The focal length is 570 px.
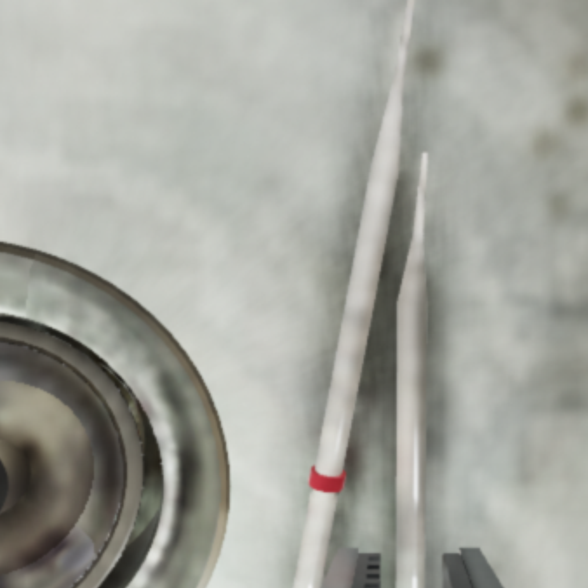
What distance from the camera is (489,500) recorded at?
0.366 ft

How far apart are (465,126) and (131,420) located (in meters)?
0.09

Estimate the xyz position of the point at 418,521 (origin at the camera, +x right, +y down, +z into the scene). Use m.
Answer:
(0.024, 0.043, 0.105)

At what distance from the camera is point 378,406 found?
11.5 centimetres

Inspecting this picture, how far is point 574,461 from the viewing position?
108mm

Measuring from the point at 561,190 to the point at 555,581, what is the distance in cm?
8.0

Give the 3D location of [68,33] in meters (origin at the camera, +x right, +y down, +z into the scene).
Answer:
(-0.039, -0.046, 0.112)

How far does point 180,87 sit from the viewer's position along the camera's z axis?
11.2 cm

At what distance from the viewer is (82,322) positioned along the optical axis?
4.79 inches

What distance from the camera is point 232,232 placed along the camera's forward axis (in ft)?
0.38

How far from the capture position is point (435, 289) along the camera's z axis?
11.1cm

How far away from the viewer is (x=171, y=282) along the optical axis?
0.12m

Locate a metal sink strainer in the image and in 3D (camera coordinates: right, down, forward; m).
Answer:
[6,548], at (-0.058, 0.053, 0.131)

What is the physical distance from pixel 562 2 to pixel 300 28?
0.165ft

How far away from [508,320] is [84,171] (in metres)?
0.09
